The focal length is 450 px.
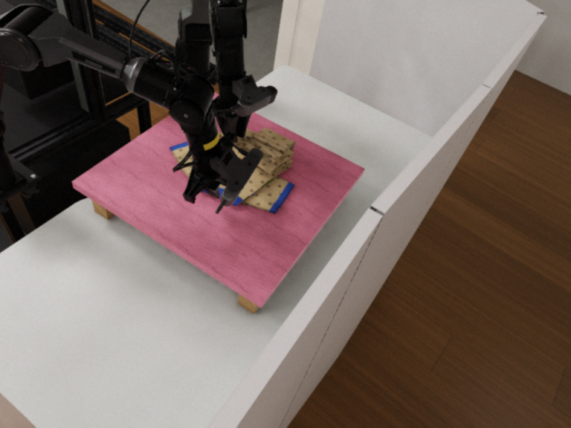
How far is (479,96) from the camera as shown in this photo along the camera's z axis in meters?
0.736

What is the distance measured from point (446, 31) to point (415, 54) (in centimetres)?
13.1

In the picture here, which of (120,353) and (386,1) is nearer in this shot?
(120,353)

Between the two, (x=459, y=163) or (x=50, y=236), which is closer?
(x=50, y=236)

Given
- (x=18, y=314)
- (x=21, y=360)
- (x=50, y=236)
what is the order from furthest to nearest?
(x=50, y=236), (x=18, y=314), (x=21, y=360)

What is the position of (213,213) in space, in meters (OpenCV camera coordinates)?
(-0.148, -0.001, 0.907)

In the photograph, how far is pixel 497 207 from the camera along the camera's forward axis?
90.60 inches

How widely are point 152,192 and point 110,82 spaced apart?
51.9cm

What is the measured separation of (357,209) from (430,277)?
38.87 inches

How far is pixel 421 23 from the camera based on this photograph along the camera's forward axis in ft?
4.308

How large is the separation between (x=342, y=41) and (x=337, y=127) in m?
0.511

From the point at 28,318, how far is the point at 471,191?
2.141 metres

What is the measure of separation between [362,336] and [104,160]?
3.847ft

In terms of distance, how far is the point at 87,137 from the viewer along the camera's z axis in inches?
56.85

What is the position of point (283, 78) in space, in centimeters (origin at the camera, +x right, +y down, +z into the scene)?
(-0.6, -44.0, 144.7)

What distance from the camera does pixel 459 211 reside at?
88.21 inches

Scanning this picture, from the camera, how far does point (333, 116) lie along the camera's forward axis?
1.353 metres

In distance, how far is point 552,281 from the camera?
2.032 meters

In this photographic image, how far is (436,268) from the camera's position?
1980 millimetres

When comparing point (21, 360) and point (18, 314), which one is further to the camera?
point (18, 314)

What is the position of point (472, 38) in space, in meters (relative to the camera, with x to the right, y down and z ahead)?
(0.494, -0.464, 1.180)

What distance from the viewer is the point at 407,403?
1.567 meters

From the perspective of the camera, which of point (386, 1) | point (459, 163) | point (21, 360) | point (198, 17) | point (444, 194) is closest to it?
point (21, 360)
